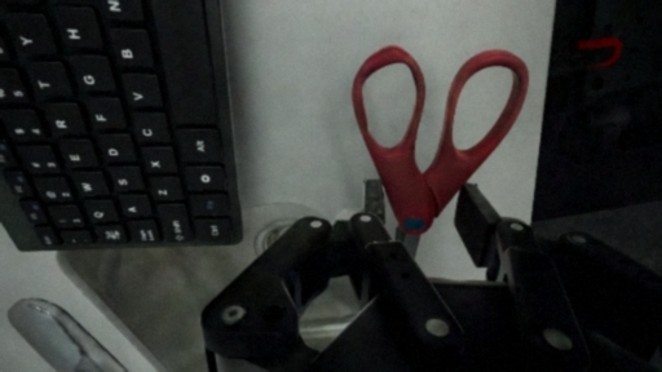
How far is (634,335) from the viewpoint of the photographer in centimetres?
10.2

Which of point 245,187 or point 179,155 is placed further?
point 245,187

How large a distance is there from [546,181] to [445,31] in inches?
11.37

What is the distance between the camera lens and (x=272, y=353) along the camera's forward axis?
0.080m

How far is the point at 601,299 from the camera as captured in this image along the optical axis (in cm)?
11.4

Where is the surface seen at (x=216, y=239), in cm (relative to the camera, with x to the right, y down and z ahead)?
(-7.2, 3.4, 21.2)

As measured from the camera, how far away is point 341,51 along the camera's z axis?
0.650 ft

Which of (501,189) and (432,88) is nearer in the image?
(432,88)

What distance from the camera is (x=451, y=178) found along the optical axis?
0.517 ft

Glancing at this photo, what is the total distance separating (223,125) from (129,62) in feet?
0.155

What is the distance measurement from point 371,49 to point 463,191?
9.9cm

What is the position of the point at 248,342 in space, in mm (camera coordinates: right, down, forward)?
(-19, 36, 78)

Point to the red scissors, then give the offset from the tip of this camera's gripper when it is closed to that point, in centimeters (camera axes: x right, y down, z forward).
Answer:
(414,195), offset (-0.3, -0.2, -0.7)

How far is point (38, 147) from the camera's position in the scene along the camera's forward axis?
6.47 inches

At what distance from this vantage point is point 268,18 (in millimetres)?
190

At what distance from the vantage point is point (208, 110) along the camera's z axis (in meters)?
0.164

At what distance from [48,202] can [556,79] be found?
0.419 meters

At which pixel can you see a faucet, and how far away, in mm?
[74, 350], 359 mm

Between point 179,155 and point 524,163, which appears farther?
point 524,163
